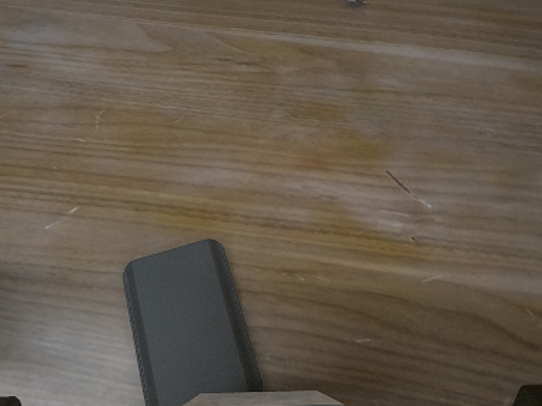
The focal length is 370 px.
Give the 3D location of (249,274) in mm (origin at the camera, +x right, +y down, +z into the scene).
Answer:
(-14, 45, 233)

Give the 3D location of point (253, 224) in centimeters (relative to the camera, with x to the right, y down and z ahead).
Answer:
(-1.2, 1.4, 24.5)

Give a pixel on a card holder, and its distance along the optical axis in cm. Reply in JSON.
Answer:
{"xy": [202, 312], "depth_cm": 21.6}

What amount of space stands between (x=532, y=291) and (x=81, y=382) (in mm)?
275

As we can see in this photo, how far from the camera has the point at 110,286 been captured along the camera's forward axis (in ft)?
0.740

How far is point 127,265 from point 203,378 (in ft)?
0.263

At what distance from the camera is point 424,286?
0.237m

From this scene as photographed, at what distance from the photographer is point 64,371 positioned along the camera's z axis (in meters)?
0.208

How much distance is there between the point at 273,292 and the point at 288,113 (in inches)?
5.14

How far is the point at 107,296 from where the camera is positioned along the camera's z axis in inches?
8.80

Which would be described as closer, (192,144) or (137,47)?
(192,144)

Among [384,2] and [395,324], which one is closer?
[395,324]

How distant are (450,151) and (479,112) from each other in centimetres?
4.3

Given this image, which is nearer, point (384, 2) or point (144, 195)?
point (144, 195)

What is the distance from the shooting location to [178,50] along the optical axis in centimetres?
29.3

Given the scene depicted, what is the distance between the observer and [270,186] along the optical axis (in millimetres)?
255

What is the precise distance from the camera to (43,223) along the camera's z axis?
9.35 inches

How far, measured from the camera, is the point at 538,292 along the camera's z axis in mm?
240
